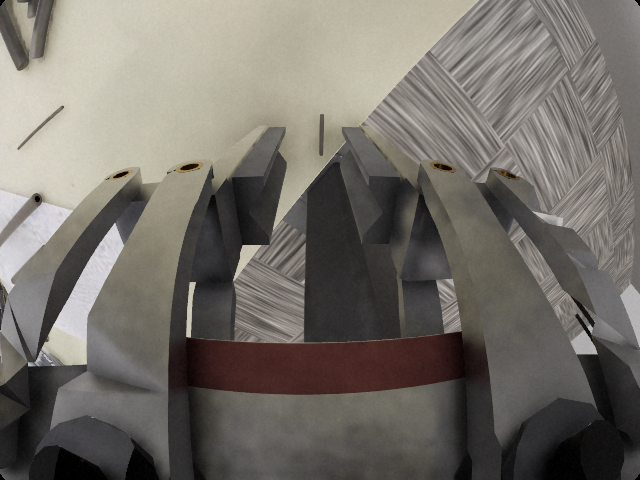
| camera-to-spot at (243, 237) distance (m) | 0.069 |
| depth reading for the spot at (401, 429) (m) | 0.016 |
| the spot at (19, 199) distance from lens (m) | 0.127 |
